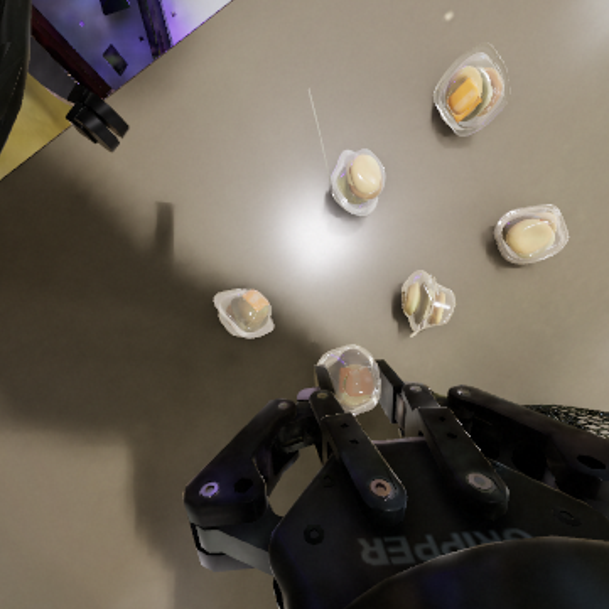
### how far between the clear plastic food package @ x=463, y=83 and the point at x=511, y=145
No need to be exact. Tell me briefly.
My estimate is 0.07 metres.

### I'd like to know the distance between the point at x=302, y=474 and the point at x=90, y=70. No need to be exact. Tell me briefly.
Straight line: 0.42 metres.

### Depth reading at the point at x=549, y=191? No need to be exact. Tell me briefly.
Maybe 0.24 metres.

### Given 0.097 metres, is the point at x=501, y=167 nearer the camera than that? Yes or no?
No

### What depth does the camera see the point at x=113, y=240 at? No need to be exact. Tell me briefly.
I'd estimate 0.20 metres.

